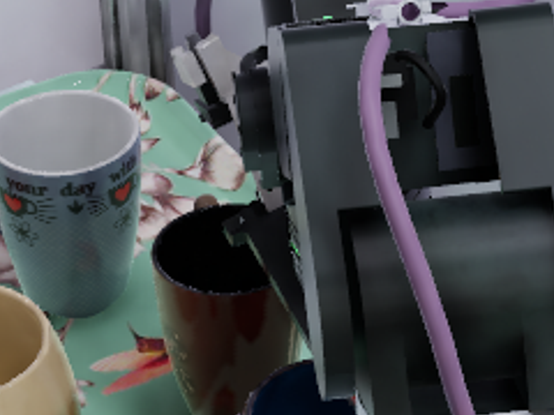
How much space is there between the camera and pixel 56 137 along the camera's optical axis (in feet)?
7.234

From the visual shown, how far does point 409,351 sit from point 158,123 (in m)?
0.765

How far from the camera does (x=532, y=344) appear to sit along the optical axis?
1.568m

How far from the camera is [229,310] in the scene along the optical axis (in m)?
2.066

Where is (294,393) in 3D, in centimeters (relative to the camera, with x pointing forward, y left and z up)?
(205.3, -0.7, -7.9)

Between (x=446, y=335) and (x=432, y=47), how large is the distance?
0.395 feet

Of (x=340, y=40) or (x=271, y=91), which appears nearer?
(x=340, y=40)

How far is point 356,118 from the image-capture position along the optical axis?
158.1 cm

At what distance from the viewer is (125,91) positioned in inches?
91.86

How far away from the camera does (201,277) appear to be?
213.0 cm

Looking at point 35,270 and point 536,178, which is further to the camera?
point 35,270

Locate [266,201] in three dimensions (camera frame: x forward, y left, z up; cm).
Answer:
(198.9, 0.4, 0.2)

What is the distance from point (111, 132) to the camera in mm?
2195

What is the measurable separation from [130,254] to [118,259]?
0.037 feet

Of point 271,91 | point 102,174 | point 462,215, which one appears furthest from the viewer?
point 102,174

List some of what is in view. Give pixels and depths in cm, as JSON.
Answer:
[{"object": "grey mug", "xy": [47, 160], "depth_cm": 220.9}]

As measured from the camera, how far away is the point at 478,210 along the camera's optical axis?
157.5cm

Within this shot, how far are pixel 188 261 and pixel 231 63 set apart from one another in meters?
0.147
